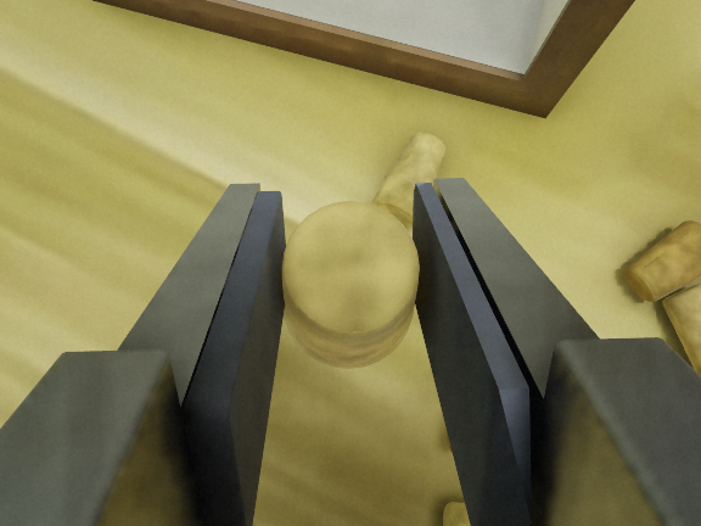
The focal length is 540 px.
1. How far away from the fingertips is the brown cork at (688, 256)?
~17.1 centimetres
